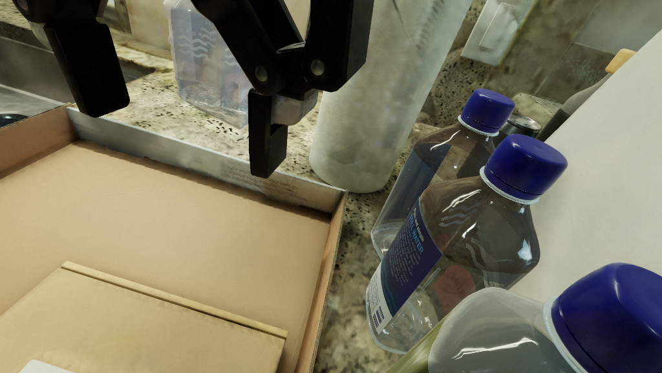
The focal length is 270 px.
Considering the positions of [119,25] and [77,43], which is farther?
[119,25]

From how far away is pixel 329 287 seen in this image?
20.4 cm

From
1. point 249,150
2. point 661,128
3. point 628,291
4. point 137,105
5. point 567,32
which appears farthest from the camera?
point 567,32

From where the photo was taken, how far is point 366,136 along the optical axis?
0.311 m

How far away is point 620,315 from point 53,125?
1.435 ft

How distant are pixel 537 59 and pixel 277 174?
534 millimetres

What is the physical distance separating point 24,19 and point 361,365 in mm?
857

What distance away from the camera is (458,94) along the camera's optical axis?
22.20 inches

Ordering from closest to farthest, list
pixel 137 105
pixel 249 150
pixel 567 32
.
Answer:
pixel 249 150 → pixel 137 105 → pixel 567 32

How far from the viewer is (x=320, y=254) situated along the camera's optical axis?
272 millimetres

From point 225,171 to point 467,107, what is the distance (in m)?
0.245

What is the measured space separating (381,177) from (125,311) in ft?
0.937

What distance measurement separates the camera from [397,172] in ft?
1.406

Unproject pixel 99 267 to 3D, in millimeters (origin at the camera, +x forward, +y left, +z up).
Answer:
(214, 181, -64)

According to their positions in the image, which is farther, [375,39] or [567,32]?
[567,32]

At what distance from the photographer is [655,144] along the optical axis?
14.9 cm

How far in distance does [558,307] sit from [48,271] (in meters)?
0.306

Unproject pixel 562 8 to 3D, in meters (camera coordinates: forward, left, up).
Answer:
(0.457, -0.387, 0.297)

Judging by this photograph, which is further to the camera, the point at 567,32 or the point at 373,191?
the point at 567,32

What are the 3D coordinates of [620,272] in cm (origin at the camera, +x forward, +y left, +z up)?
(7.3, -7.7, -2.3)

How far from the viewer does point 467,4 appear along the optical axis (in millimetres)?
248

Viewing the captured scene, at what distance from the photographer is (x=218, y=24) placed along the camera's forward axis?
0.260 ft

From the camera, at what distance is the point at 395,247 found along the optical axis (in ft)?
0.647
